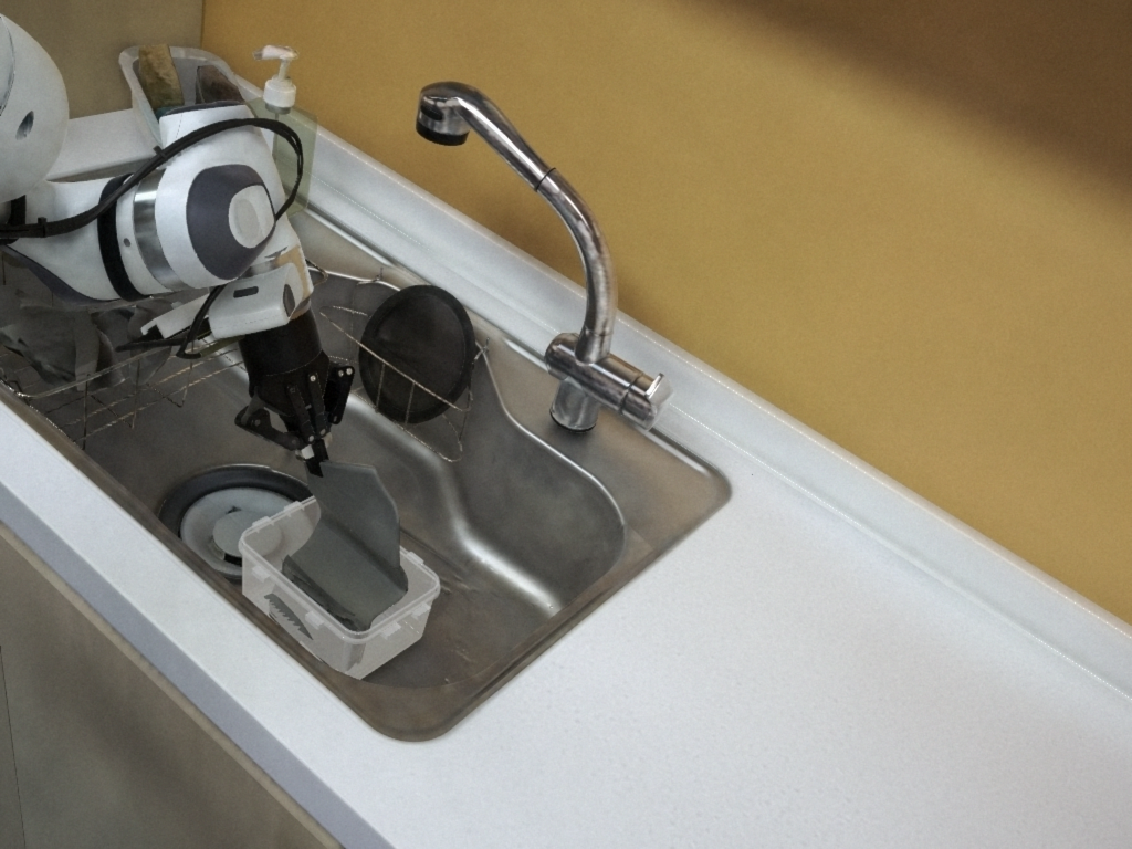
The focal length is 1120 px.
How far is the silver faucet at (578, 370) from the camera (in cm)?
115.9
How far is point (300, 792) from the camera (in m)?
0.801
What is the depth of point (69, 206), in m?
0.869
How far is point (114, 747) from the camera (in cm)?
101.3
